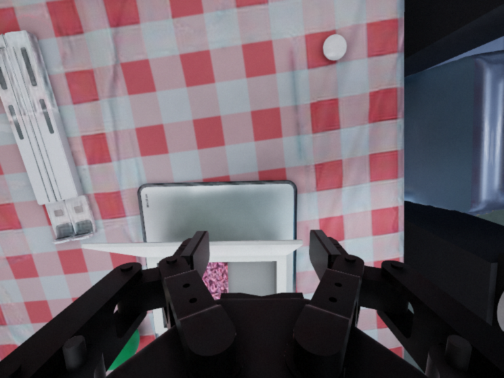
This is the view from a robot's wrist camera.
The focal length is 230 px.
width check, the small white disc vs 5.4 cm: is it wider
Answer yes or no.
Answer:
No.
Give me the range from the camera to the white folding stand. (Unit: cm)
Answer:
29.7 cm.
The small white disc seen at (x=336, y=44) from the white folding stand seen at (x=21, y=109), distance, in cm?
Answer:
41.3 cm.
